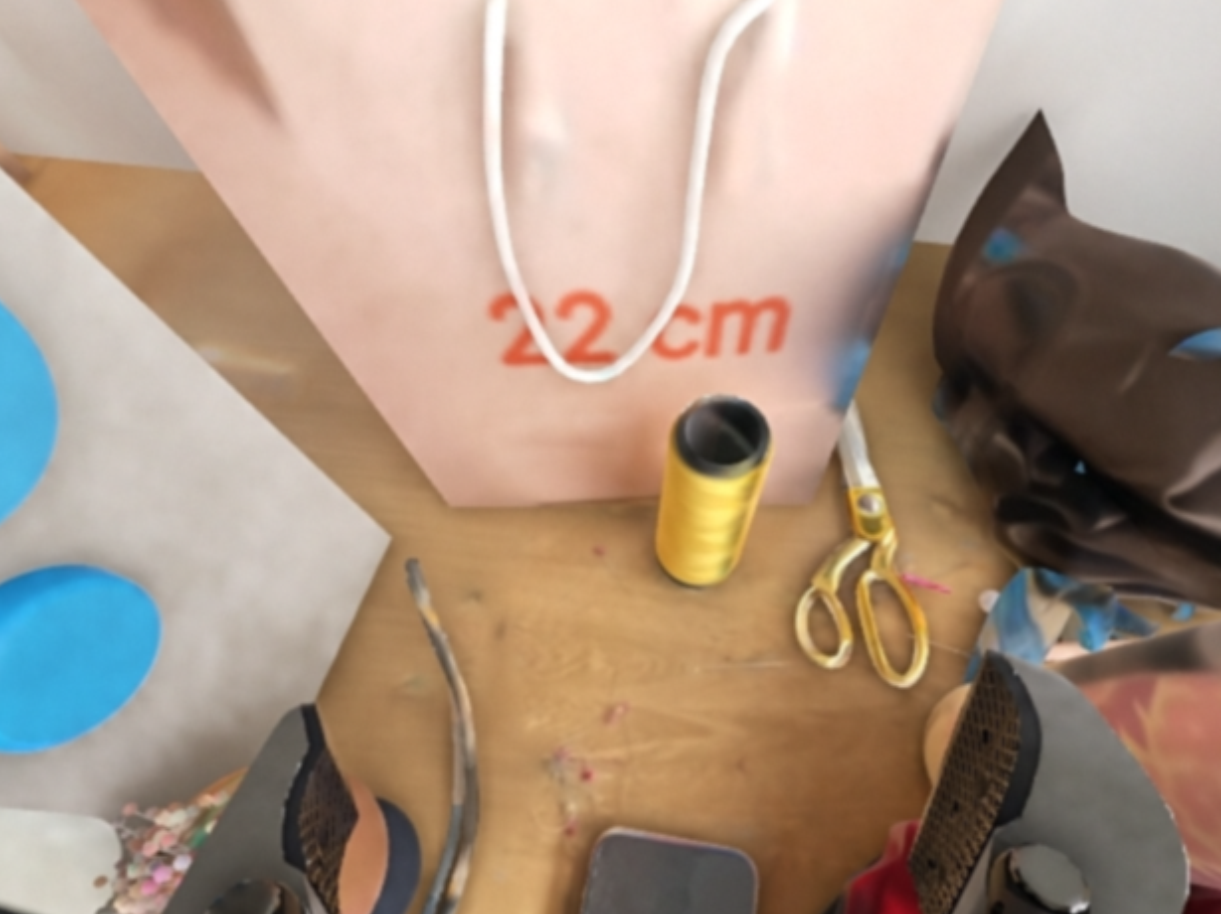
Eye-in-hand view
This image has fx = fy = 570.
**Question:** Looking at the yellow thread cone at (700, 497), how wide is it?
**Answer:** About 4.3 cm across.

